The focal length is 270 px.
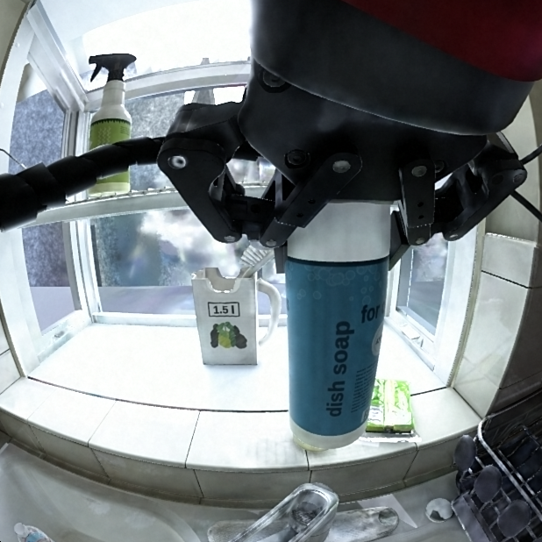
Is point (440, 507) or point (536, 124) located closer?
point (536, 124)

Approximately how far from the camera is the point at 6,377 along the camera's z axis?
0.32m

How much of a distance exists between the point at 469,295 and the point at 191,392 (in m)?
0.49

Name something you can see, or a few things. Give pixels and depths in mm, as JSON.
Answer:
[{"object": "spray bottle", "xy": [113, 117], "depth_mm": 288}, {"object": "faucet", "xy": [353, 524], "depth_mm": 219}, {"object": "white carton-shaped jug", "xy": [228, 338], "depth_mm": 478}]

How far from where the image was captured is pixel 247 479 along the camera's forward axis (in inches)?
10.49

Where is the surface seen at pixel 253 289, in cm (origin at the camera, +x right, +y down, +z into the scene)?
(-3.1, 3.2, 45.5)

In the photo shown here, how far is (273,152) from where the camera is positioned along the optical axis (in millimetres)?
74

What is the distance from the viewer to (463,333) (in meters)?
0.35

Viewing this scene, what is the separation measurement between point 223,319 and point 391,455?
1.161 feet

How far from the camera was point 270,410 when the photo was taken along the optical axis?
372 millimetres

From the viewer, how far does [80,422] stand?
29.6 centimetres

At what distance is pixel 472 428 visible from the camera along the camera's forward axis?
0.878 feet

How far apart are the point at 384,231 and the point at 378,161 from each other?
2.10 inches

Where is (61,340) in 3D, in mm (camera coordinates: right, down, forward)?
(-533, 178, 513)

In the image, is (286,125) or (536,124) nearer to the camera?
(286,125)

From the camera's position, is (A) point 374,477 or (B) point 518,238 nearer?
(B) point 518,238

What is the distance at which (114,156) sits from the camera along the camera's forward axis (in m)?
0.07
